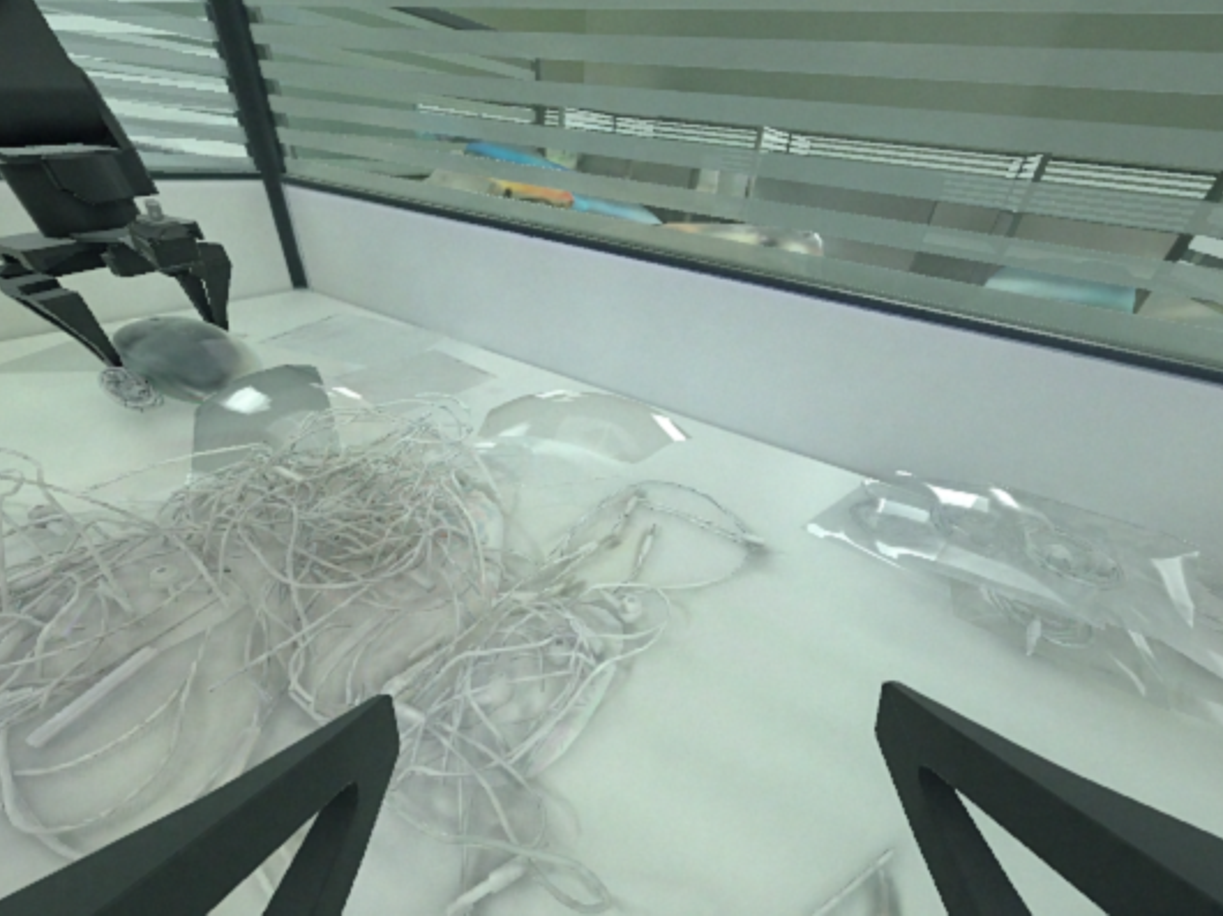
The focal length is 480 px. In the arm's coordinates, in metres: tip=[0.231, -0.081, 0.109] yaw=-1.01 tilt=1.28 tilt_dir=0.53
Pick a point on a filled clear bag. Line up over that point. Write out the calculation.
Filled clear bag: pixel (1150, 589)
Spot straight below the gripper: (605, 899)
Offset right in the image ≈ 0.261 m
Offset up in the image ≈ 0.099 m
Image right, in the arm's axes = (cos(yaw), sin(yaw)) = (cos(-1.01), sin(-1.01)) = (0.532, -0.847)
Image up, in the arm's axes = (-sin(yaw), cos(yaw)) = (0.847, 0.532)
Move = offset right × image right + offset up × image up = 0.261 × (0.532, -0.847) + 0.099 × (0.847, 0.532) = (0.223, -0.168) m
Goal = tip + move = (0.231, -0.081) + (0.223, -0.168) = (0.454, -0.249) m
Distance to move = √(0.223² + (-0.168)²) = 0.279 m
Already lined up (within 0.02 m)? 0.279 ≥ 0.02, so no
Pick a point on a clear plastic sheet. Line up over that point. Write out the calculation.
Clear plastic sheet: pixel (603, 432)
Spot straight below the gripper: (605, 899)
Offset right in the image ≈ -0.012 m
Offset up in the image ≈ 0.273 m
Image right, in the arm's axes = (cos(yaw), sin(yaw)) = (cos(-1.01), sin(-1.01)) = (0.532, -0.847)
Image up, in the arm's axes = (-sin(yaw), cos(yaw)) = (0.847, 0.532)
Move = offset right × image right + offset up × image up = -0.012 × (0.532, -0.847) + 0.273 × (0.847, 0.532) = (0.225, 0.155) m
Goal = tip + move = (0.231, -0.081) + (0.225, 0.155) = (0.456, 0.074) m
Distance to move = √(0.225² + 0.155²) = 0.273 m
Already lined up (within 0.02 m)? 0.273 ≥ 0.02, so no
